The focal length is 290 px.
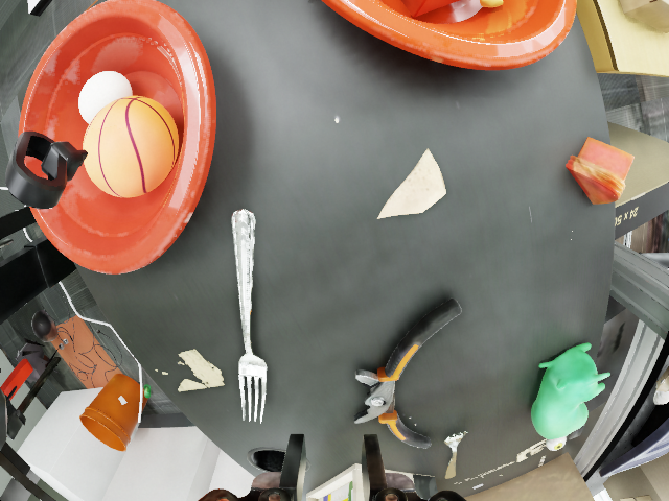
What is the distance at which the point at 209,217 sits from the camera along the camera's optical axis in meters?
0.190

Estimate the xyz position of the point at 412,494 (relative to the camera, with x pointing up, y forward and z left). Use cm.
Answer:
(-9.4, 8.3, -3.0)

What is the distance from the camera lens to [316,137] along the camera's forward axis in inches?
6.75

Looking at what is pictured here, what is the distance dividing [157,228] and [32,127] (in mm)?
144

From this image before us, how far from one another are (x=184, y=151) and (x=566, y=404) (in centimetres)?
37.8

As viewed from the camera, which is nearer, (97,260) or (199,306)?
(97,260)

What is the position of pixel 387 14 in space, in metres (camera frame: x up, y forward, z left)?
(0.106, 0.100, -0.024)

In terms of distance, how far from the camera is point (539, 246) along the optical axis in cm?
19.7

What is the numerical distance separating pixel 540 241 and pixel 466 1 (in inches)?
7.41

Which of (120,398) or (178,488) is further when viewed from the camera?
(120,398)

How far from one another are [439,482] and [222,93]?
1.830 ft

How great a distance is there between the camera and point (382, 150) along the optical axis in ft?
0.572

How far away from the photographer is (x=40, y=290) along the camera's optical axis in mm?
310

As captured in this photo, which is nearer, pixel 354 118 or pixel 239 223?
pixel 354 118

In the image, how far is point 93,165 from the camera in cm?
11.4

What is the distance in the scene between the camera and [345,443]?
0.285 m

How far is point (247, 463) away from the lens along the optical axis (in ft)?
1.026
